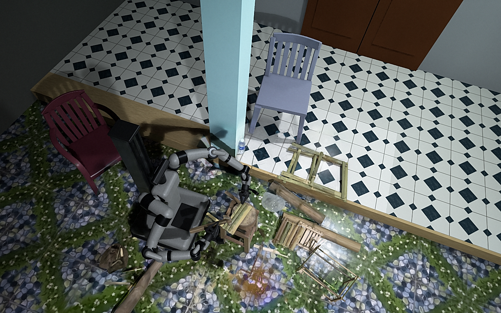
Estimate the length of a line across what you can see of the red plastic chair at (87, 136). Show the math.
Physical size ≈ 50.5 cm
Edge pixels: (64, 157), (115, 113)
Size in pixels = √((115 - 64)² + (157 - 113)²) = 67 px
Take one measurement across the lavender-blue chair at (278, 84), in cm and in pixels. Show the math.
Physical size ≈ 43.5 cm
Edge pixels: (261, 81), (310, 92)
Size in pixels = √((310 - 261)² + (92 - 81)²) = 50 px
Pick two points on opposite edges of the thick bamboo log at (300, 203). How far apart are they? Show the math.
Physical size ≈ 53.9 cm
Edge pixels: (271, 183), (324, 219)
Size in pixels = √((324 - 271)² + (219 - 183)²) = 64 px
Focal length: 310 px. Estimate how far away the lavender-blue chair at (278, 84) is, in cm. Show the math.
Distance from the camera = focal length · physical size / size in pixels = 310 · 43.5 / 50 = 269.7 cm
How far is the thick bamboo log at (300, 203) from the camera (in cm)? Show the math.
Distance from the camera = focal length · physical size / size in pixels = 310 · 53.9 / 64 = 261.1 cm
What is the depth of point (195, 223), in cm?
244.3
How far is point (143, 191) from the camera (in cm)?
213.1
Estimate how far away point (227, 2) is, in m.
1.618
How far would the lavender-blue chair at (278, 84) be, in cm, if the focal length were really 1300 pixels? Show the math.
Distance from the camera = focal length · physical size / size in pixels = 1300 · 43.5 / 50 = 1131.0 cm
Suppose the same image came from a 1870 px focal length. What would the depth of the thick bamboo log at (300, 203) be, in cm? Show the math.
Distance from the camera = focal length · physical size / size in pixels = 1870 · 53.9 / 64 = 1574.9 cm
